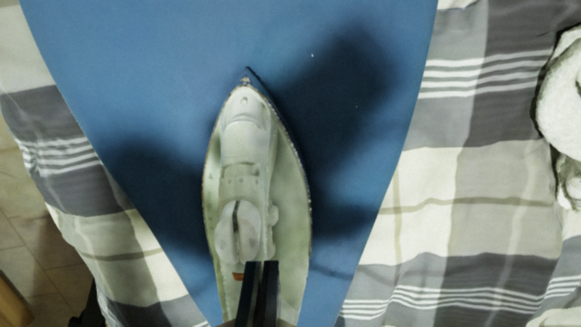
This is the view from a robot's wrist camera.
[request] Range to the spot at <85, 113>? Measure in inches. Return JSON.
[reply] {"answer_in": 9.6}
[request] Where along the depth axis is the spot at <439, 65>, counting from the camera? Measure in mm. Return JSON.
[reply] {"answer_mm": 267}
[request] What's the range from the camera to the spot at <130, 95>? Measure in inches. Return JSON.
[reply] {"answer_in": 9.4}
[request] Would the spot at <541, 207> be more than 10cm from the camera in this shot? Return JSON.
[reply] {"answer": true}
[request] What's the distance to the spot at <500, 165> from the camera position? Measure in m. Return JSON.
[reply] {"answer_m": 0.307}
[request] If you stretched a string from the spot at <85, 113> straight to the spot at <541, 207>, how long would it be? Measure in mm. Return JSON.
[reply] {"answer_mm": 506}
